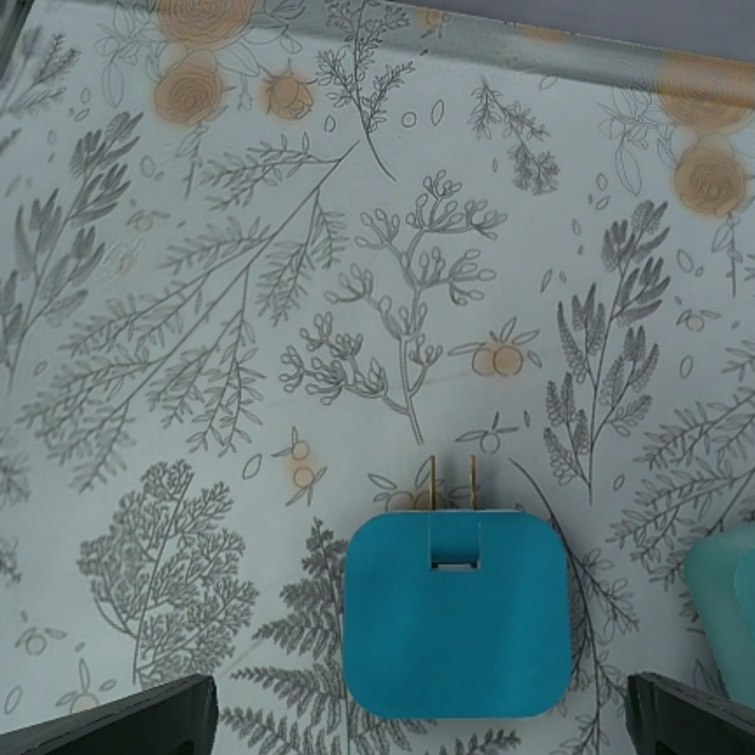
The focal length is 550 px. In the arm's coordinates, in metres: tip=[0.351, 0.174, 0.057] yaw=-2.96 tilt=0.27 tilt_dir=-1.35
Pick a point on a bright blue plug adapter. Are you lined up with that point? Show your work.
Bright blue plug adapter: at (397, 628)
Where the gripper would land: (429, 661)
Gap right in the picture ≈ -0.009 m
Gap up in the picture ≈ 0.009 m
Picture right, in the arm's axes = (cos(yaw), sin(yaw)) = (cos(-2.96), sin(-2.96)) = (-0.984, -0.181)
Picture up, in the arm's axes = (-sin(yaw), cos(yaw)) = (0.181, -0.984)
Move = gap right × picture right + gap up × picture up = -0.009 × (-0.984, -0.181) + 0.009 × (0.181, -0.984) = (0.010, -0.007) m
Target = tip + move = (0.351, 0.174) + (0.010, -0.007) = (0.361, 0.167) m
Length of the move = √(0.010² + (-0.007)²) = 0.012 m
Lined up (within 0.02 m)? 0.012 < 0.02, so yes
